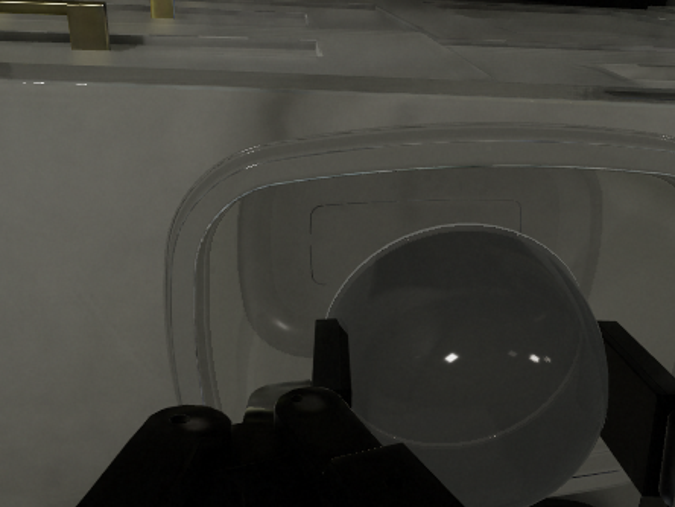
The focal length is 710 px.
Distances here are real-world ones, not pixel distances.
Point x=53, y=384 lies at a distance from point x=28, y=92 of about 0.113m.
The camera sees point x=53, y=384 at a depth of 0.275m.
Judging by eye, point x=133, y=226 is 0.252m from the camera.
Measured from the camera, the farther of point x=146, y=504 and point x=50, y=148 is point x=50, y=148.
